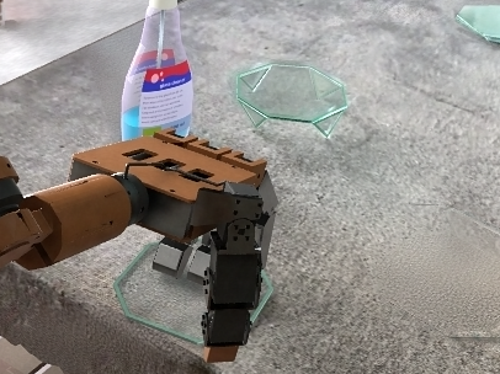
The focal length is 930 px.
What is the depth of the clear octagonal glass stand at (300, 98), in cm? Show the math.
True size: about 14.9 cm
Endpoints: (236, 90), (347, 105)
Size in pixels = sqrt((347 - 236)^2 + (105 - 90)^2) = 112 px
Distance from the camera = focal length * true size / size in pixels = 930 * 14.9 / 112 = 123.7 cm
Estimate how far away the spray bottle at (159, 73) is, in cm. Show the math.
True size: about 8.0 cm
Endpoints: (128, 72), (191, 75)
Size in pixels = sqrt((191 - 128)^2 + (75 - 72)^2) = 63 px
Distance from the camera = focal length * true size / size in pixels = 930 * 8.0 / 63 = 118.1 cm
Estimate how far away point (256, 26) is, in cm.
153.4
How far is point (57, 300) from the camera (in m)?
0.916
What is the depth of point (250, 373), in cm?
84.3
